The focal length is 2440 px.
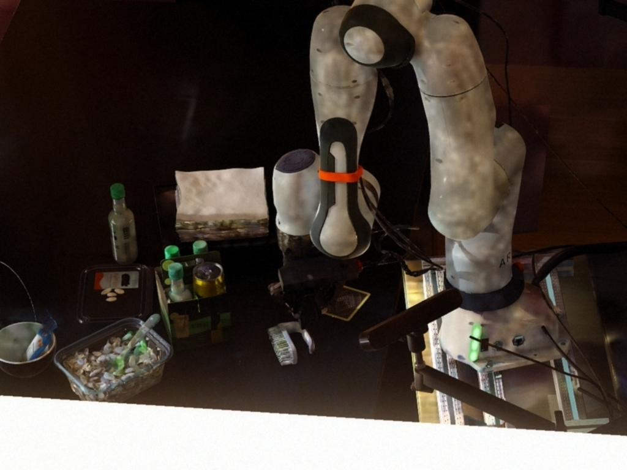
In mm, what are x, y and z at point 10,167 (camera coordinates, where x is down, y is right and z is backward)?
(-134, -602, -4837)

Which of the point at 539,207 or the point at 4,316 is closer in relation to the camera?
the point at 4,316

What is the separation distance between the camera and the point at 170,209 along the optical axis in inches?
182.15

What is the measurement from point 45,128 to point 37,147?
69 mm

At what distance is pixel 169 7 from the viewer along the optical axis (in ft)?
17.353

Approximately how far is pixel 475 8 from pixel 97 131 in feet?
4.138

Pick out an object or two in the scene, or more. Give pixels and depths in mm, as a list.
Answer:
- yellow can [210, 286]: 4275 mm
- scrub brush [286, 344]: 4290 mm
- blue snack packet [49, 324]: 4316 mm
- bottle carrier box [196, 328]: 4324 mm

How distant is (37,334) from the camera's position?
4317mm

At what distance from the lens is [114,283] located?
14.793 feet

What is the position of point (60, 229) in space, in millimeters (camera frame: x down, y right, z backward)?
(-11, -485, -4663)

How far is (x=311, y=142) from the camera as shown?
484.8 centimetres

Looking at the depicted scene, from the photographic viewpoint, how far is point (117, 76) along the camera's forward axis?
16.673 feet

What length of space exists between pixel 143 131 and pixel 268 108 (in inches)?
10.19

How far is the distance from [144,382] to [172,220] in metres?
0.455

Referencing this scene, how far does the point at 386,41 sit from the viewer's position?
376.2 cm

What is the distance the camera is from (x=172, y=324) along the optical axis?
430.7 centimetres

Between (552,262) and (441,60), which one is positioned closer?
(441,60)

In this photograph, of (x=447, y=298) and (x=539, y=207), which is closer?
(x=447, y=298)
